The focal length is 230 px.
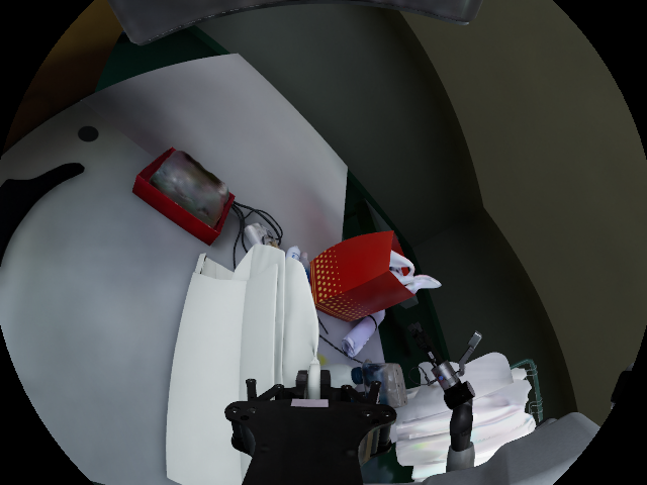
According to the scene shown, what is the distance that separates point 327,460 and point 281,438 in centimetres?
2.4

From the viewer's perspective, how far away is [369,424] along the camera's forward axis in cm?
8.5

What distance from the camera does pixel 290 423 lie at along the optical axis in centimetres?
8.6

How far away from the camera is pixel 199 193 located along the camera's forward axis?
1.360ft

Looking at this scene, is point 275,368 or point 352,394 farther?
point 275,368

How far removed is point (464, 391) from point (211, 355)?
2.002 feet

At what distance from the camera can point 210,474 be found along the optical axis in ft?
0.488

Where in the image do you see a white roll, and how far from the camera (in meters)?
(356, 337), 0.672 meters

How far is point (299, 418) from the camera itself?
0.299ft

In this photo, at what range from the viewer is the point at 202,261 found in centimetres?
40.1

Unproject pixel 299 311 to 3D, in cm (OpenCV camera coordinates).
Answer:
(-2.3, 6.6, 21.1)

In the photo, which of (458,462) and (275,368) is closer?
(275,368)

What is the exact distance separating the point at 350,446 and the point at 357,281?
0.515 meters

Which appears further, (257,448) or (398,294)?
(398,294)

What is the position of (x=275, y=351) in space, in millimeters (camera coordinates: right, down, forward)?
(-49, 110, 213)

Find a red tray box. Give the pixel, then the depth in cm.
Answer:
[194, 225], 41.5 cm

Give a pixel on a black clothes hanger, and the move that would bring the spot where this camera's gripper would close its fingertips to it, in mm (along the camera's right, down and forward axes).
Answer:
[72, 173], offset (-438, -230, 58)

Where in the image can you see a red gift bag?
(334,282)

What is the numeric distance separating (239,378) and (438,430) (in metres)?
0.922

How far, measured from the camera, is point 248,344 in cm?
24.7

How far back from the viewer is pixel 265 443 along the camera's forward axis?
0.229 feet
